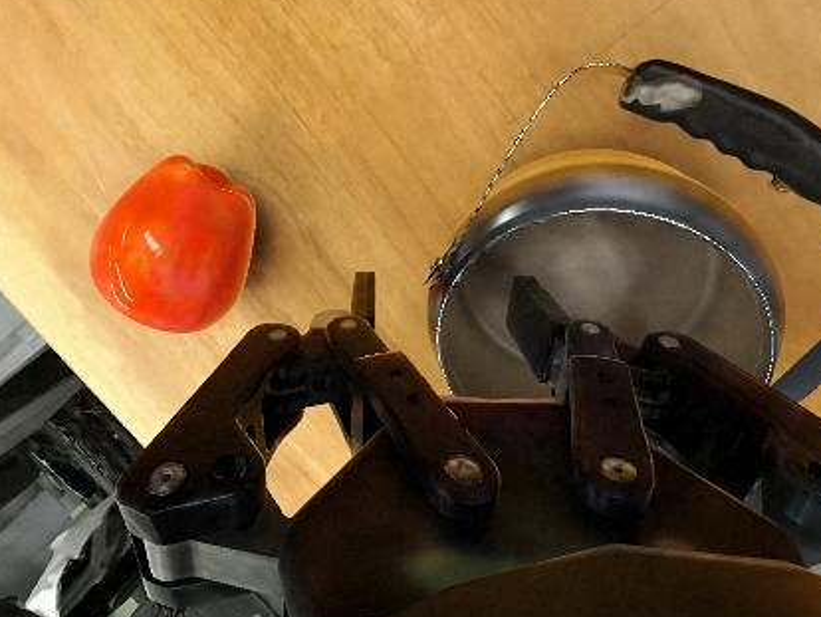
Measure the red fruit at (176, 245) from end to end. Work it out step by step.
Actual size: about 8.7 cm
Edges: (137, 323), (216, 166)
Apparent size = sqrt((216 - 137)^2 + (323 - 166)^2) = 176 px
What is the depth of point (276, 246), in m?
0.259
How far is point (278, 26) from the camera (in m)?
0.209
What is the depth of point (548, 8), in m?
0.173
